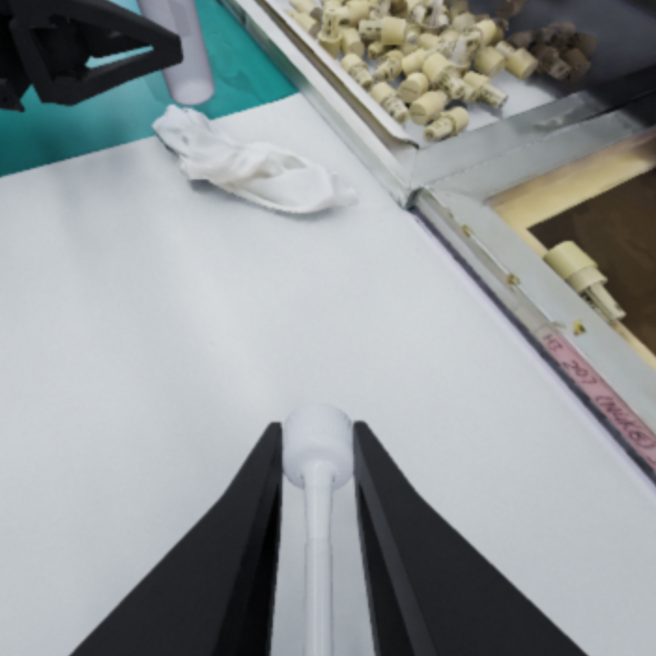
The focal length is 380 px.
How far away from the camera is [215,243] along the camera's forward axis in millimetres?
245

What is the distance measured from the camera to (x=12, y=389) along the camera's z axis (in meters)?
0.201

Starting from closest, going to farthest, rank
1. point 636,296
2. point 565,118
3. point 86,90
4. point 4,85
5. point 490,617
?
point 490,617, point 4,85, point 86,90, point 636,296, point 565,118

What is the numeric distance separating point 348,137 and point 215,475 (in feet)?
0.803

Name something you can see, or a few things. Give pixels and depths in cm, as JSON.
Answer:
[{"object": "bottle", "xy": [180, 14], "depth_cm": 17.6}, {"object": "white cloth", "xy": [275, 185], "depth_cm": 25.2}]

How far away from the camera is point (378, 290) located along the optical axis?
24.2cm

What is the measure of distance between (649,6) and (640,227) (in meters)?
0.390

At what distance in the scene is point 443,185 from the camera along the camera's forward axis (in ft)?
0.804

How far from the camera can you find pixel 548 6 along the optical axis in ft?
1.327

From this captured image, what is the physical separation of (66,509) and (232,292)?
13.3 cm

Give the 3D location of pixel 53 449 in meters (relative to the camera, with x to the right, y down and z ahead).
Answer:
(-0.140, 0.056, 0.193)

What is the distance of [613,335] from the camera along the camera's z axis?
21.5 centimetres

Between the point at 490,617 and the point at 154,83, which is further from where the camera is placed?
the point at 154,83

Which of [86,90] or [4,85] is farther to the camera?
[86,90]

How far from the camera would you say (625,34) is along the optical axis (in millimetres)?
392

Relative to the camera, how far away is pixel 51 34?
16.9 cm

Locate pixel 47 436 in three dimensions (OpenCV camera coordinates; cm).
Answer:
(-14.5, 5.1, 19.5)

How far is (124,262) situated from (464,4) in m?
0.411
